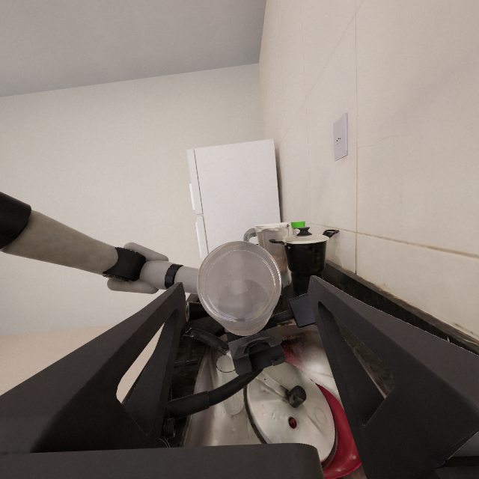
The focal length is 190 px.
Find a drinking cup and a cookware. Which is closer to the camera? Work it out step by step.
Drinking cup: pixel (239, 277), depth ≈ 10.5 cm
Cookware: pixel (301, 237), depth ≈ 61.4 cm
Comparison: 10.5 < 61.4
Closer: drinking cup
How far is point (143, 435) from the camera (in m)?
0.068
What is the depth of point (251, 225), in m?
1.478
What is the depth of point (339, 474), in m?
0.311
